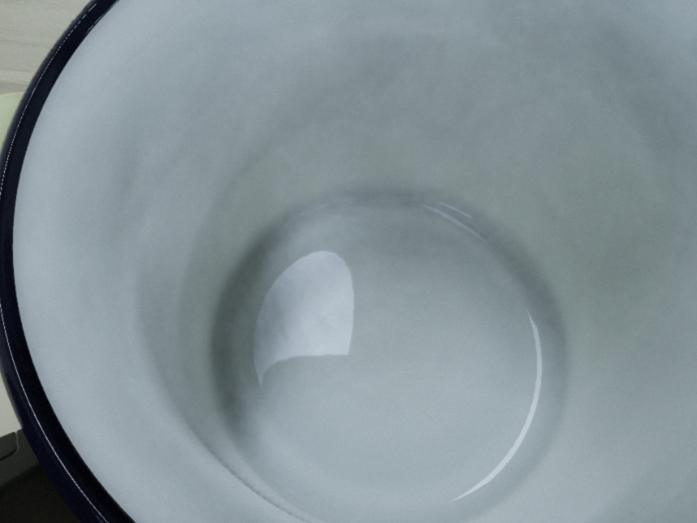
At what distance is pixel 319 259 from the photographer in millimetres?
136

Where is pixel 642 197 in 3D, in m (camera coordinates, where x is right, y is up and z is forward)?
(0.047, 0.010, 0.089)

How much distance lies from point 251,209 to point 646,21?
0.263 ft

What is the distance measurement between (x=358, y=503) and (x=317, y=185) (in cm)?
7.2

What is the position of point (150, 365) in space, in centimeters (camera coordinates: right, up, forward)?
(-2.5, -1.3, 6.8)

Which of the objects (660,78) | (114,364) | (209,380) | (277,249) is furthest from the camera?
(277,249)

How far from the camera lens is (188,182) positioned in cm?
9.2

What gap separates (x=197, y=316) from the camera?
0.11 metres

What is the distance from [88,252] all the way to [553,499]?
0.247ft

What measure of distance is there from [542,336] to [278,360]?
0.06 m

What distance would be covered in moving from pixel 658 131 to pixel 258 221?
0.268 ft

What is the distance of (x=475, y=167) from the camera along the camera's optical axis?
0.12 meters

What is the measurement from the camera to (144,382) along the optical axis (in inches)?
2.45

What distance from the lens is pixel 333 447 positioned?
0.12 m

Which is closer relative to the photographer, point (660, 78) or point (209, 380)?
point (660, 78)

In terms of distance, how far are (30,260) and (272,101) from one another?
56 millimetres

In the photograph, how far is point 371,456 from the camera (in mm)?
118

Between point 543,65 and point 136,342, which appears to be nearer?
point 136,342

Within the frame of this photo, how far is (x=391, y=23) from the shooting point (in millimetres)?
92

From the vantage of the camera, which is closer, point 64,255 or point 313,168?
point 64,255

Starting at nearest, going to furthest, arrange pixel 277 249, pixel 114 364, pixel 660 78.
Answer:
pixel 114 364 → pixel 660 78 → pixel 277 249

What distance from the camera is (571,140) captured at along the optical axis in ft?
0.32

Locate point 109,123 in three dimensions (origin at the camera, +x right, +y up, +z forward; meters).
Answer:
(-0.031, 0.018, 0.069)
